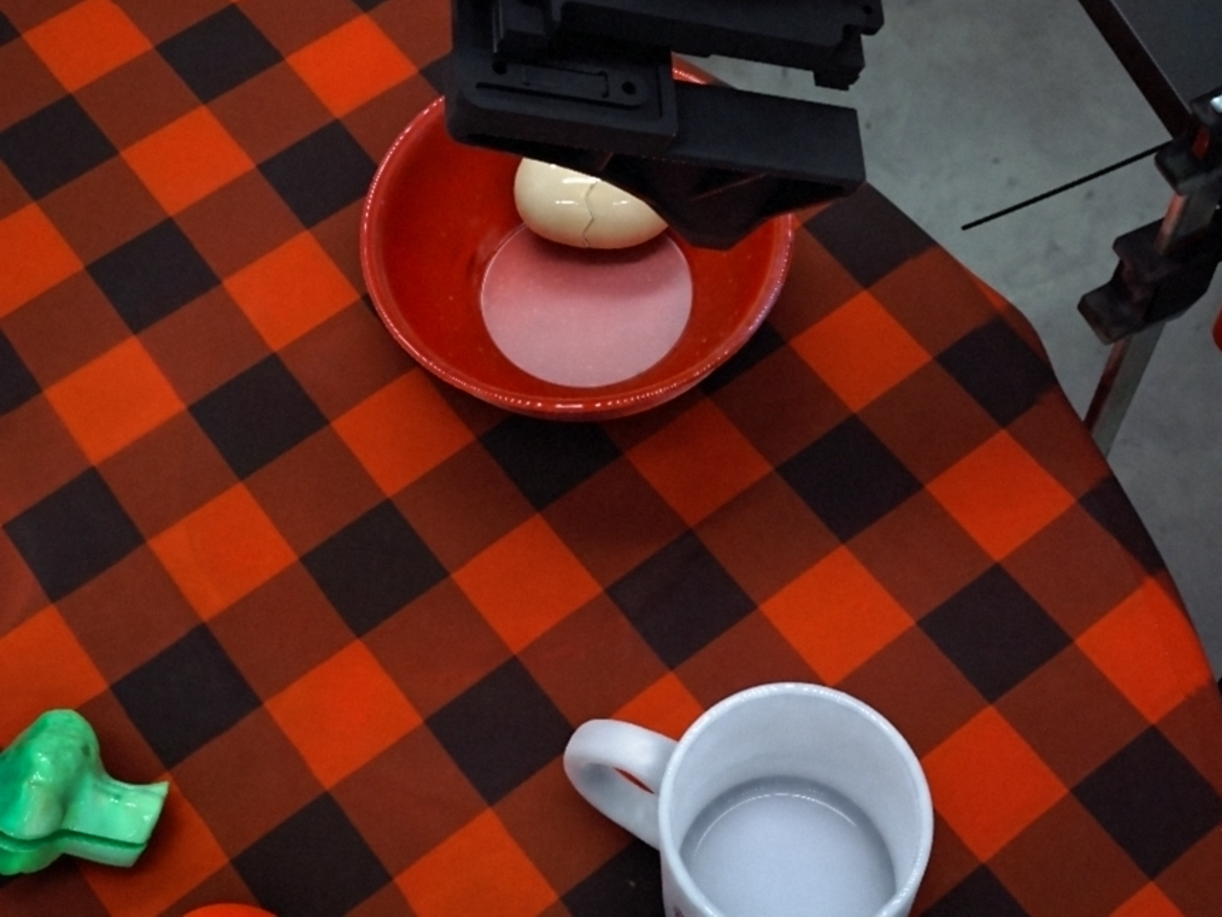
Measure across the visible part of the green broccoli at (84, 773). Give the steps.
Physical span ≈ 3.7 cm
Edges: (83, 831), (86, 721)
Span in the image = sqrt((86 - 83)^2 + (831 - 721)^2) = 110 px
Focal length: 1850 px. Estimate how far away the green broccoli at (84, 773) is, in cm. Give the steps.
Distance = focal length * physical span / span in the image = 1850 * 3.7 / 110 = 62.2 cm
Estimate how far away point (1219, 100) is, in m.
0.586
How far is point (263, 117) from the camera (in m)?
0.791
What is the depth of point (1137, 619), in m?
0.685
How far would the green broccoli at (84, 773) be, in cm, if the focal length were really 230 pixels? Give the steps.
Distance = focal length * physical span / span in the image = 230 * 3.7 / 110 = 7.7 cm
